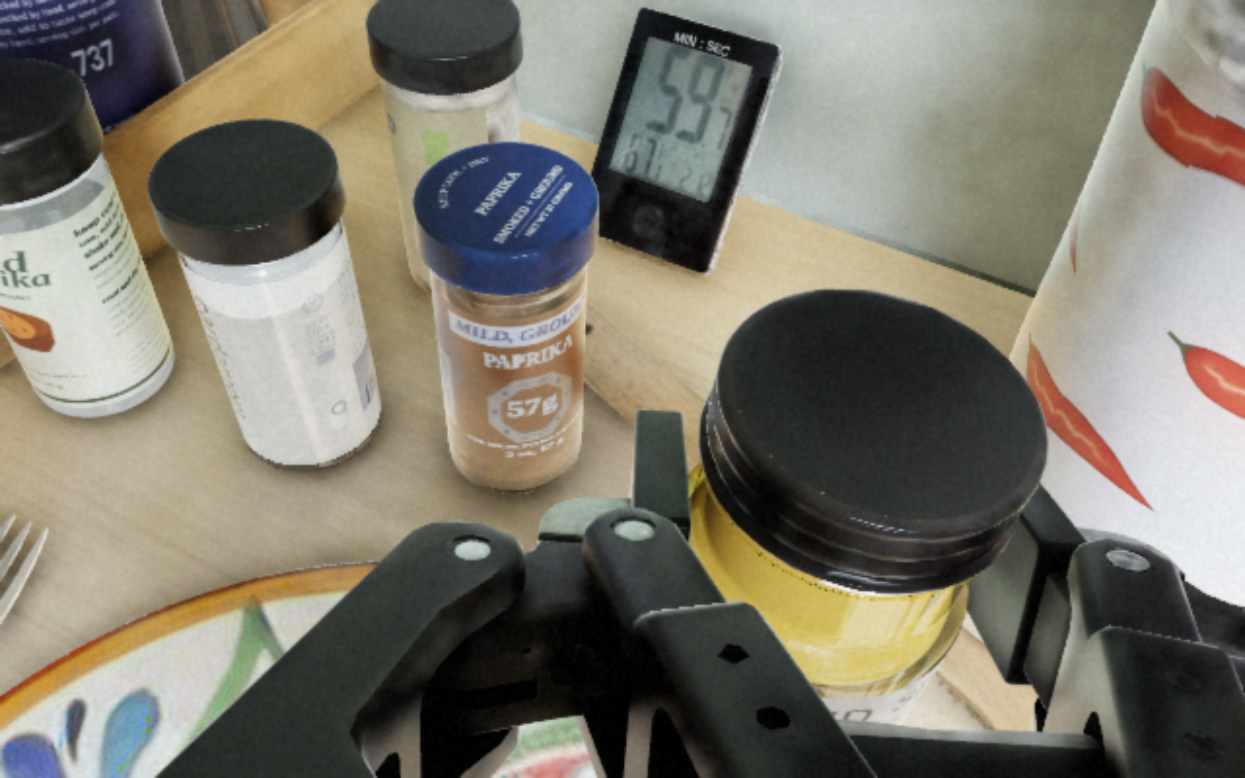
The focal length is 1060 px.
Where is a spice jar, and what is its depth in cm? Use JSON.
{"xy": [69, 236], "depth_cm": 31.3}
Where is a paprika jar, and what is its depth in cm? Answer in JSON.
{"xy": [485, 349], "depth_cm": 29.8}
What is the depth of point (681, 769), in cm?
10.4
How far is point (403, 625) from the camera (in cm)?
10.4
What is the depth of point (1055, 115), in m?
0.378
